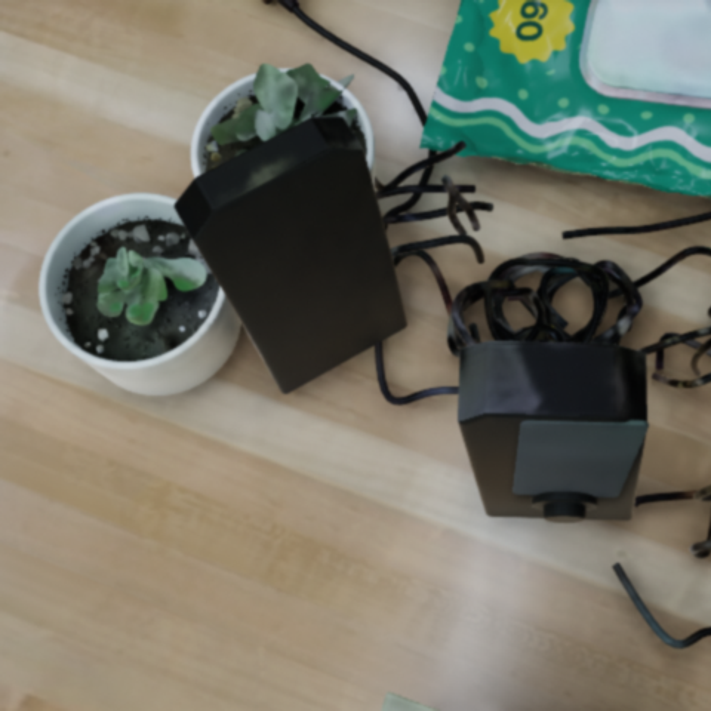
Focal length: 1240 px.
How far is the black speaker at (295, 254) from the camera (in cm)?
46.5
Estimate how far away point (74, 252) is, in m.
0.552
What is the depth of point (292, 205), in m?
0.439
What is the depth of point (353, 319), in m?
0.543
